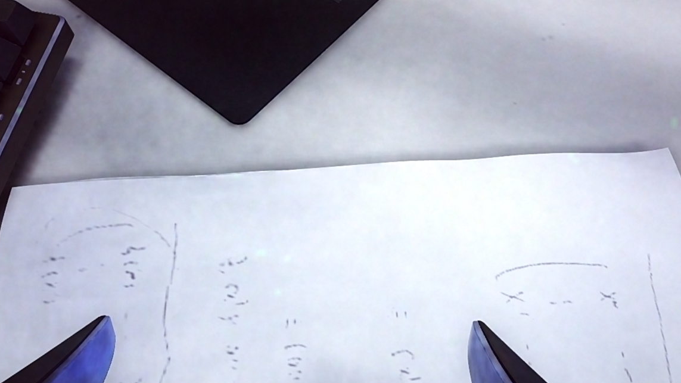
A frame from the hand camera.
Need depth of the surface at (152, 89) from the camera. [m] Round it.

0.21 meters.

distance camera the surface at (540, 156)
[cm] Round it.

19 centimeters.

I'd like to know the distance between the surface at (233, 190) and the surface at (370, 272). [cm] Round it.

7 centimeters.

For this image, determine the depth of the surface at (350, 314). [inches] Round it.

6 inches.

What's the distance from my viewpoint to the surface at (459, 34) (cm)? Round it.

23 centimeters.

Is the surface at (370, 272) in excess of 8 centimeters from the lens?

Yes.

